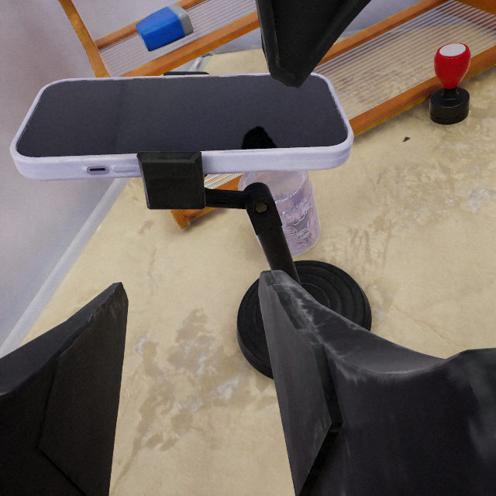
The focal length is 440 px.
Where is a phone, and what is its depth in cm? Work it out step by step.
Pixel: (280, 122)
Edge pixels: (17, 131), (347, 118)
Apparent span = sqrt((347 - 17)^2 + (131 - 118)^2) = 330 px
Real span ≈ 15.0 cm
Depth = focal length * real span / apparent span = 440 * 15.0 / 330 = 20.0 cm
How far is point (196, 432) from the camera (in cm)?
34.1
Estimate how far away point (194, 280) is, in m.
0.443
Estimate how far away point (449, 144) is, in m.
0.466
